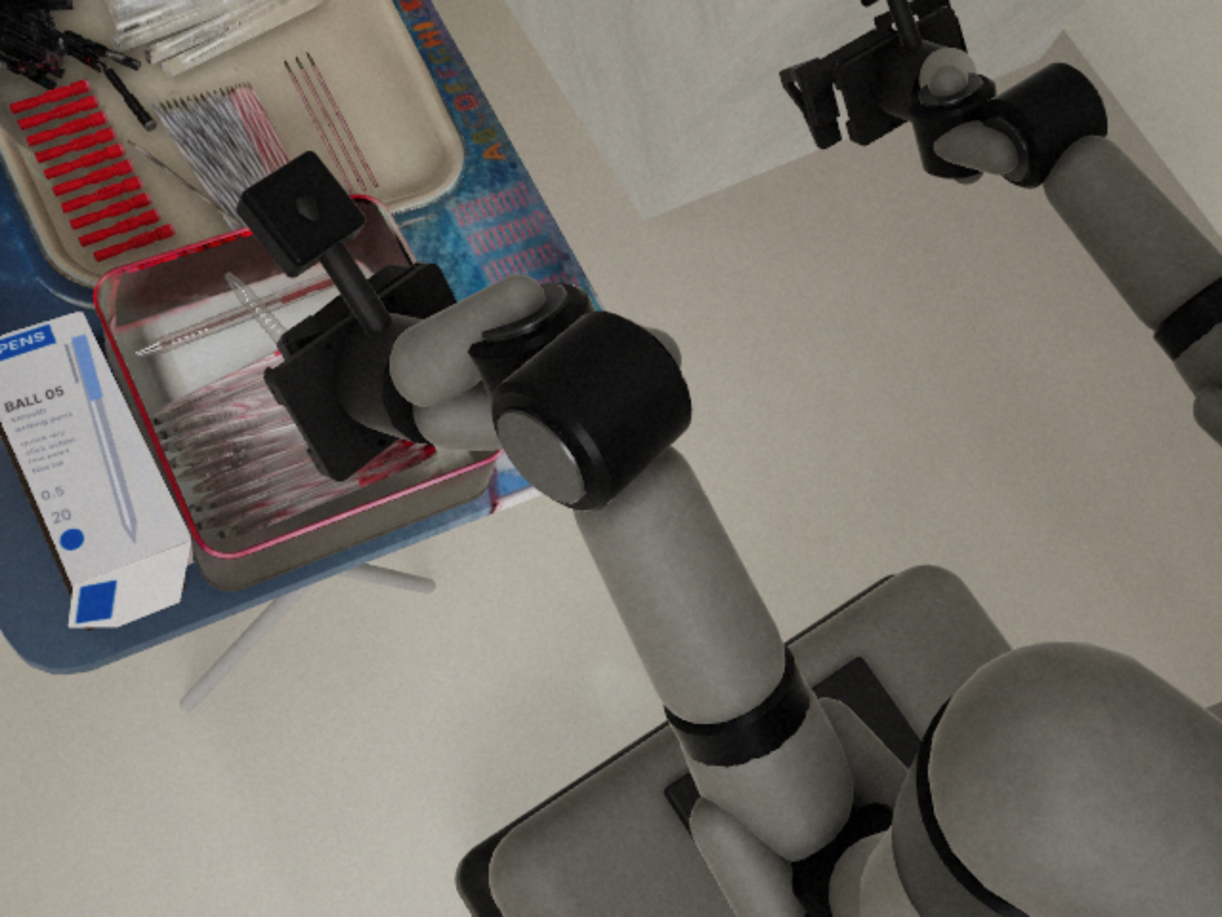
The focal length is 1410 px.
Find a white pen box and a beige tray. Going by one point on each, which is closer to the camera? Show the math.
White pen box: at (84, 509), depth ≈ 69.4 cm
Beige tray: at (348, 50), depth ≈ 91.6 cm
Compare the depths: 69.4 < 91.6
Closer: white pen box
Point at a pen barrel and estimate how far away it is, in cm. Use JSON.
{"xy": [136, 18], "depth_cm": 87.9}
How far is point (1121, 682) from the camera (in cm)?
40.6
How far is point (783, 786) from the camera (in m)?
0.624
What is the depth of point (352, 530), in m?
0.765
